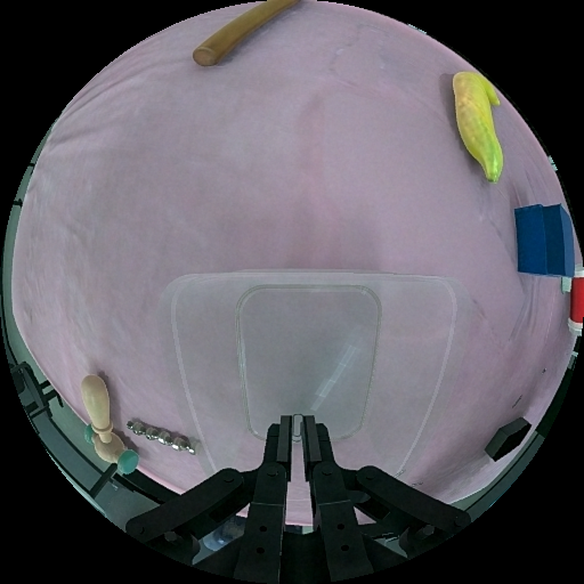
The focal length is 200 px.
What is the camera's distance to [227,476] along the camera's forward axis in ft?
0.183

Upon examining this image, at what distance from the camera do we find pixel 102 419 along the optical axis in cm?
10.5

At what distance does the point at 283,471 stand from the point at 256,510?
25 millimetres

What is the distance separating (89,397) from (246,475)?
165 millimetres

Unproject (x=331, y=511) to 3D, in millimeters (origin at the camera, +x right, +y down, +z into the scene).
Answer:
(13, 75, 38)

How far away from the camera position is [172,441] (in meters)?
0.120

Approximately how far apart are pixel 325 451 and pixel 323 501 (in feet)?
0.108

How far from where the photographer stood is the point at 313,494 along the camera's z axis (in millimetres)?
61

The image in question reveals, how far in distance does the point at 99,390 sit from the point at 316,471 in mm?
191

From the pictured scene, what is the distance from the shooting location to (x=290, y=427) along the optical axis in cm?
9.3

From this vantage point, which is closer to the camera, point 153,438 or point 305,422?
point 305,422

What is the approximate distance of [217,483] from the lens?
0.052m

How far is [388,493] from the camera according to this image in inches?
1.74

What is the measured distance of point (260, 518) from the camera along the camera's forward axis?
0.036 metres

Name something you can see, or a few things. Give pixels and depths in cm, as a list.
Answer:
- yellow banana [489, 178]: 8.2 cm

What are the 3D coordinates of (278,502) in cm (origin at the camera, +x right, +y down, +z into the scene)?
(-0.5, 7.9, 4.6)

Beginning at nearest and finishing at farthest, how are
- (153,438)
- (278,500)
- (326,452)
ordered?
1. (278,500)
2. (326,452)
3. (153,438)

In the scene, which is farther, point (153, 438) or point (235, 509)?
point (153, 438)
